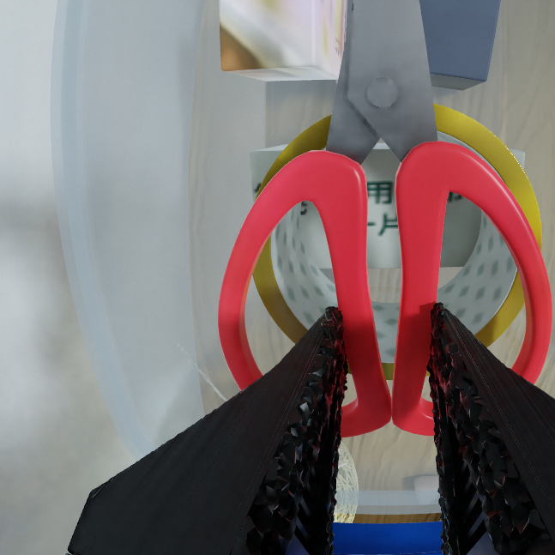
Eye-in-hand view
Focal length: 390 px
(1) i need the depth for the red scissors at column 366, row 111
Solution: 7.8 cm.
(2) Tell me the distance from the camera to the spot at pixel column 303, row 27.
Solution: 12.3 cm.
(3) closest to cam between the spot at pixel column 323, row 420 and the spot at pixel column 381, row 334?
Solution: The spot at pixel column 323, row 420.
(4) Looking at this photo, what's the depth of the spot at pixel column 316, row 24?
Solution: 12.2 cm.
